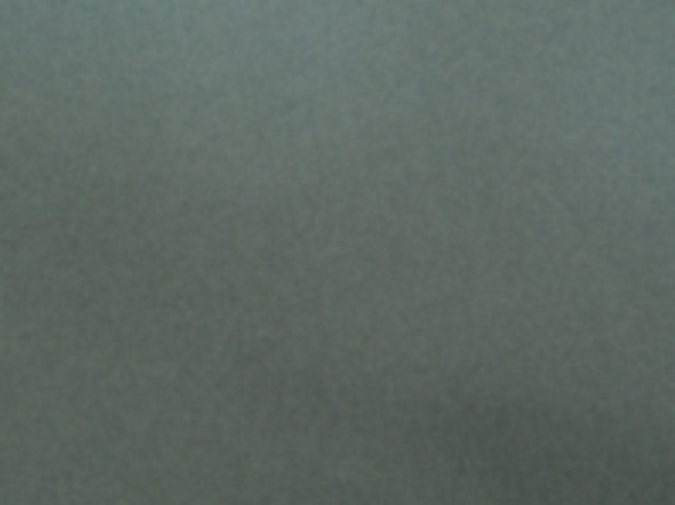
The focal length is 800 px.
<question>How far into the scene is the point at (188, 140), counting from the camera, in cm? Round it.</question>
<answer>43 centimetres</answer>
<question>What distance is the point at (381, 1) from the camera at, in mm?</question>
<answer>419 millimetres</answer>
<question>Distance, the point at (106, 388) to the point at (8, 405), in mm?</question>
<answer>55 millimetres</answer>
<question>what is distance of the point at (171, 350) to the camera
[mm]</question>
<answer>443 millimetres</answer>
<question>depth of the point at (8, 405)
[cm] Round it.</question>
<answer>44 centimetres</answer>
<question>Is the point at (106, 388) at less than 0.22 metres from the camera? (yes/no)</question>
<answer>no</answer>
